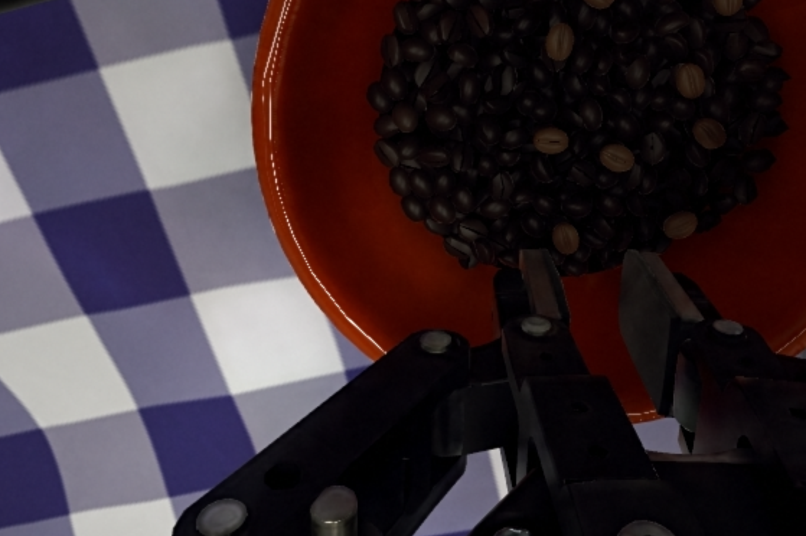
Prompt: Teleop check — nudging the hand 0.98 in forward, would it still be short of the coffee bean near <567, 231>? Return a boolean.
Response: true

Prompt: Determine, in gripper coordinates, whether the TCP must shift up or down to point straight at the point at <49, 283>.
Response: down

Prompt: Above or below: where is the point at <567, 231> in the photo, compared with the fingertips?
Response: above

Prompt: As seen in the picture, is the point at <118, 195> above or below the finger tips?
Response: above

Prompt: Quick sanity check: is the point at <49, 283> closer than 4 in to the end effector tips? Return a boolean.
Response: false

